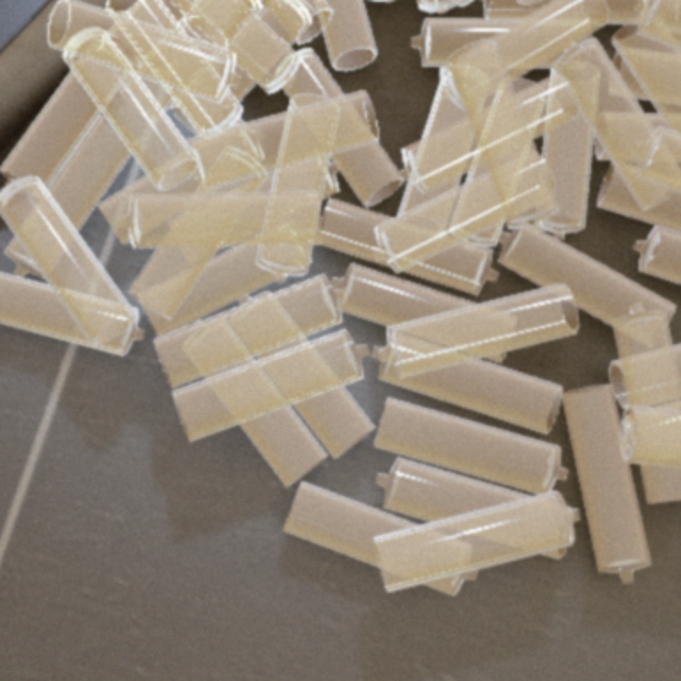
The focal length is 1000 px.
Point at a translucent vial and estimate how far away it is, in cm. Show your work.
Location: (408, 558)
Endpoints: (379, 565), (580, 513)
Size in the image = sqrt((580 - 379)**2 + (565 - 513)**2) = 208 px
Physical size ~ 5.4 cm
Depth = focal length * physical size / size in the image = 1000 * 5.4 / 208 = 26.0 cm
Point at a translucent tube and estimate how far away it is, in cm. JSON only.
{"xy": [667, 254], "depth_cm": 28.1}
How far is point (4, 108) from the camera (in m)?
0.29
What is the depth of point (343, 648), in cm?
27.1
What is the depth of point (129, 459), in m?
0.28
